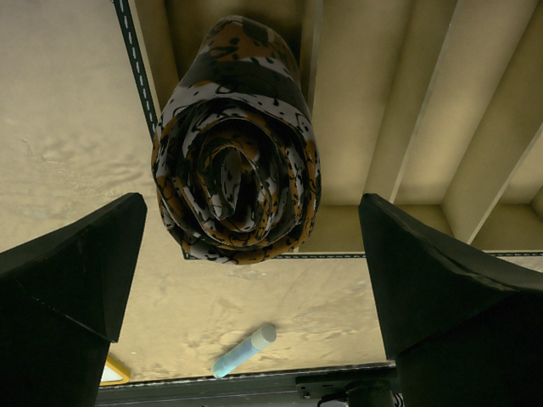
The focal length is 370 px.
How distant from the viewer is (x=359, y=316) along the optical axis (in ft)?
1.33

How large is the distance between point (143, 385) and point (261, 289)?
309 millimetres

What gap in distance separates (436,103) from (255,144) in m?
0.12

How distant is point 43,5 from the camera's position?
0.574 ft

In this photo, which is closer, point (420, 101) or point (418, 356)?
point (418, 356)

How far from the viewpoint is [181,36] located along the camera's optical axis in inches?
7.03

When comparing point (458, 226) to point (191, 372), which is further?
point (191, 372)

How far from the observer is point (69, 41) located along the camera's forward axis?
0.19 meters

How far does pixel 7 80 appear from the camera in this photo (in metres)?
0.20

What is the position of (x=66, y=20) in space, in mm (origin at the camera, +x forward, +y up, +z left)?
(180, 89, 100)

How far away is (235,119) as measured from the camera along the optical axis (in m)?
0.14

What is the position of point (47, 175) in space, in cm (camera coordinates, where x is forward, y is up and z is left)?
(25.1, 1.9, 15.2)

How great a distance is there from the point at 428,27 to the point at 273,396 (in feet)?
1.85

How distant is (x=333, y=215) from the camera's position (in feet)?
0.85

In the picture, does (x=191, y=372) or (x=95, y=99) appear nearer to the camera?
(x=95, y=99)

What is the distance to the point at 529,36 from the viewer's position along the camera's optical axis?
17.6 cm

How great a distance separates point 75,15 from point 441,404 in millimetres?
214
